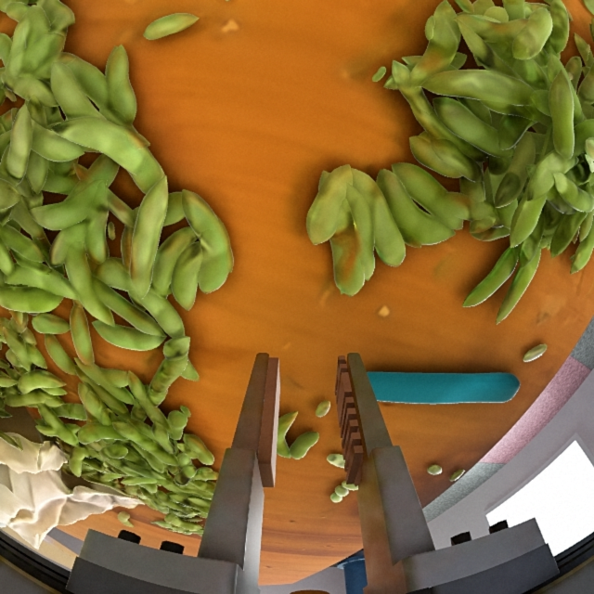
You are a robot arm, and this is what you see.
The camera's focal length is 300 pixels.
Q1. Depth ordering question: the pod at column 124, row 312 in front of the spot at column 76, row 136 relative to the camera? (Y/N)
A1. N

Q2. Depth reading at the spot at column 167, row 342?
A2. 0.138m

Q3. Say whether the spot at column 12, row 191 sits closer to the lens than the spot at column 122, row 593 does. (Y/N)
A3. N

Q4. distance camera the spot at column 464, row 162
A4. 0.101m

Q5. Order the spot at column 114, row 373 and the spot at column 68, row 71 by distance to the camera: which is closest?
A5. The spot at column 68, row 71

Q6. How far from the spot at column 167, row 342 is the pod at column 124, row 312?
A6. 0.026m

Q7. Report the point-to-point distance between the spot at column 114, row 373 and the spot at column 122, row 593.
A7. 0.156m

